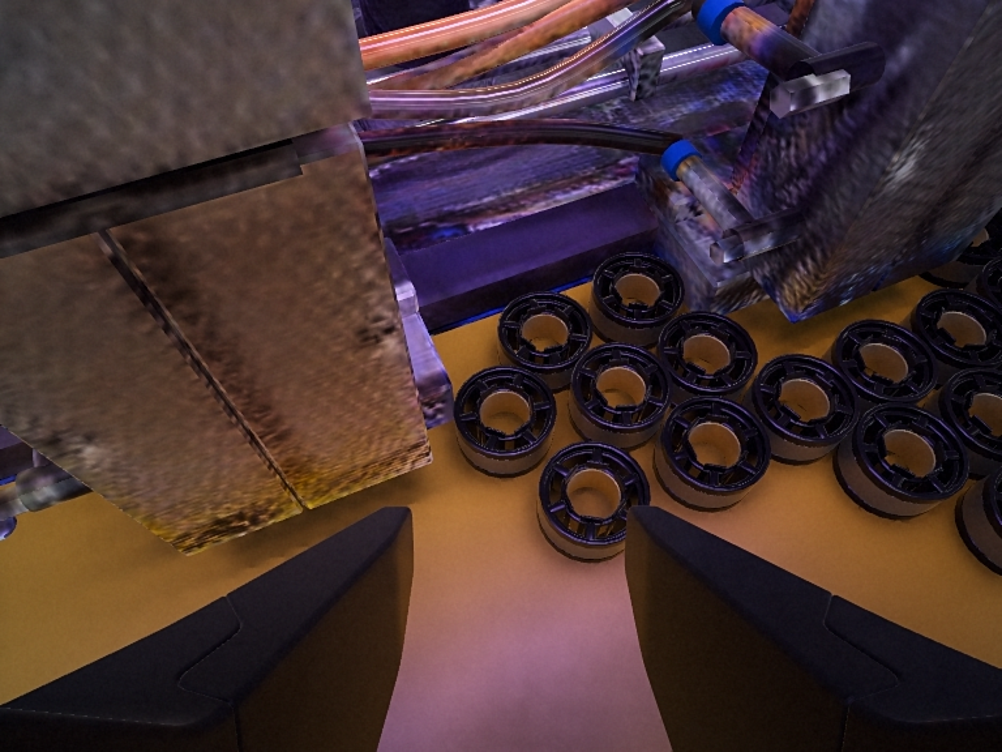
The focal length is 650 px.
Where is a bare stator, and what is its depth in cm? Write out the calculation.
Pixel: (860, 458)
Endpoints: (862, 507), (941, 418)
Size in pixels = √((941 - 862)² + (507 - 418)²) = 119 px
Actual size ≈ 2.9 cm
Depth = focal length · actual size / size in pixels = 650 · 2.9 / 119 = 15.8 cm
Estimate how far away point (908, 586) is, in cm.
15.2
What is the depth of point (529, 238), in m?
0.188
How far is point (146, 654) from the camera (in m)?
0.049
